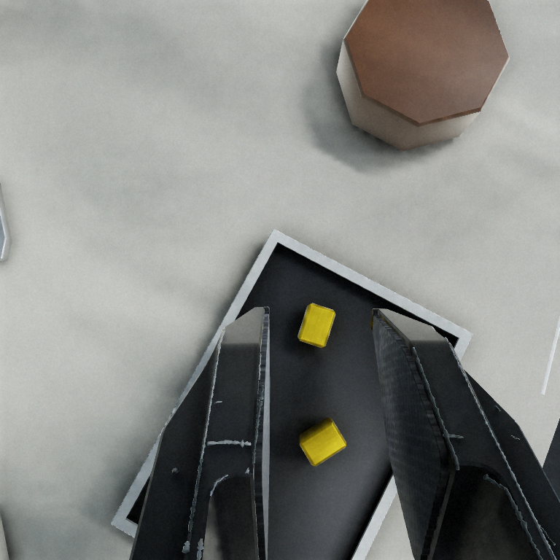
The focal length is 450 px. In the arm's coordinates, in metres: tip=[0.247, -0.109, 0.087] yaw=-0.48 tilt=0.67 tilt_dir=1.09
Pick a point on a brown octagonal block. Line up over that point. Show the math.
Brown octagonal block: pixel (405, 75)
Spot straight below the gripper: (316, 319)
Offset right in the image ≈ 0.026 m
Offset up in the image ≈ 0.068 m
Image right, in the arm's axes = (cos(yaw), sin(yaw)) = (cos(-0.48), sin(-0.48)) = (0.887, -0.462)
Image up, in the arm's axes = (-sin(yaw), cos(yaw)) = (0.462, 0.887)
Move = offset right × image right + offset up × image up = 0.026 × (0.887, -0.462) + 0.068 × (0.462, 0.887) = (0.054, 0.048) m
New position = tip + move = (0.247, -0.109) + (0.054, 0.048) = (0.301, -0.061) m
Length of the move = √(0.054² + 0.048²) = 0.072 m
Lined up before moving (within 0.02 m)? 0.072 ≥ 0.02, so no
